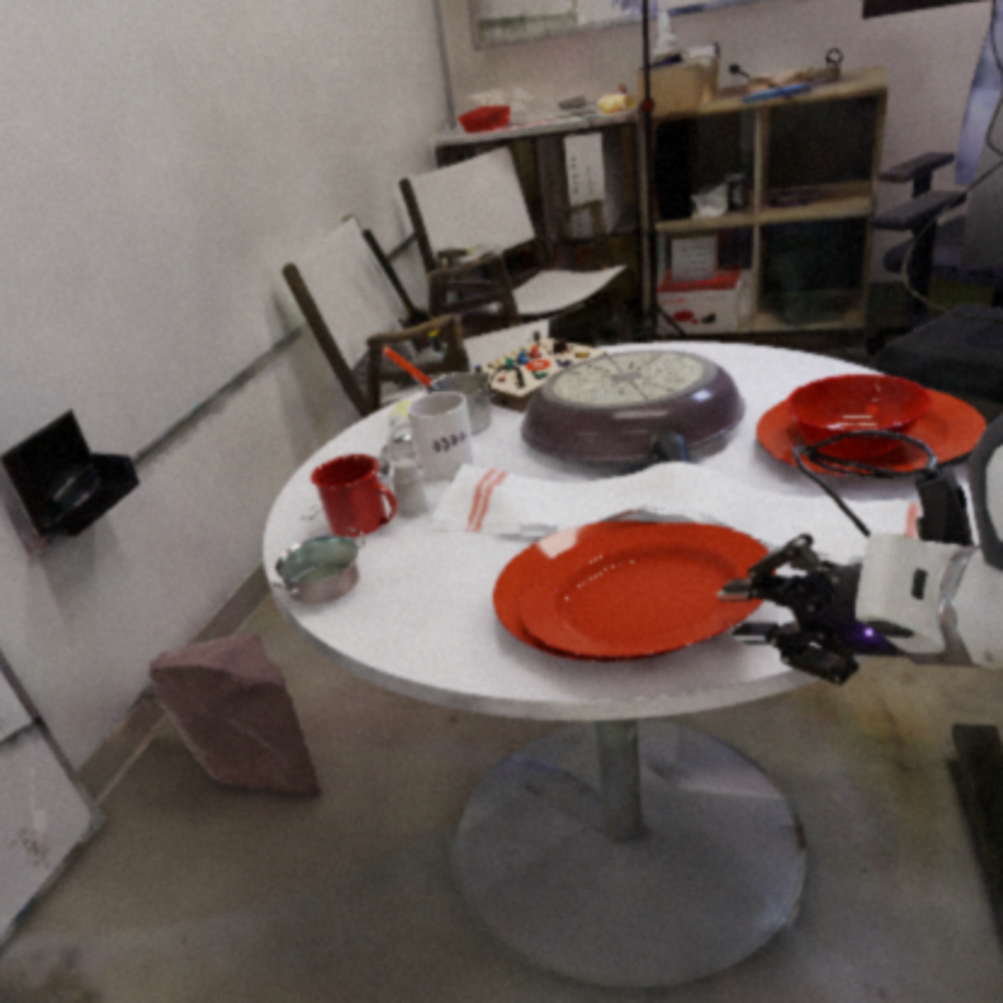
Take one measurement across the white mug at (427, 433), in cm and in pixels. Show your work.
Physical size ~ 12.1 cm
Edge pixels: (422, 396), (435, 480)
Apparent size = sqrt((435 - 422)**2 + (480 - 396)**2) = 85 px
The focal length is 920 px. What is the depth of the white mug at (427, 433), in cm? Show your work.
Depth = focal length * physical size / apparent size = 920 * 12.1 / 85 = 131.0 cm
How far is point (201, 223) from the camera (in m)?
2.132
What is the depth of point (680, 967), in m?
1.410
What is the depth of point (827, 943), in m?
1.418
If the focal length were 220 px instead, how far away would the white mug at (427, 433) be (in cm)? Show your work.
Depth = focal length * physical size / apparent size = 220 * 12.1 / 85 = 31.3 cm
